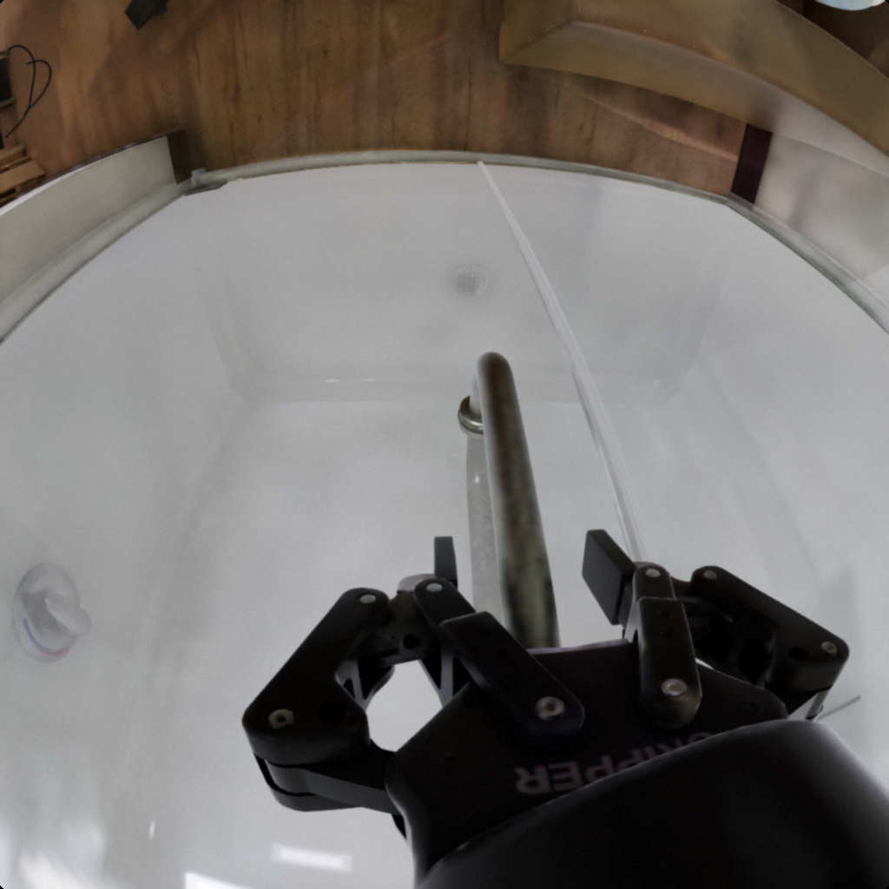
<question>I want to know the distance between the gripper fingertips and the spot at [491, 455]. In cm, please. Just the number.</question>
<answer>4.2</answer>
<question>Is 2 cm more than the distance from the fingertips to the spot at [489, 434]?</question>
<answer>no</answer>
<question>Give me the fingertip distance to the spot at [488, 376]. In cm, please. Just the number.</question>
<answer>9.1</answer>
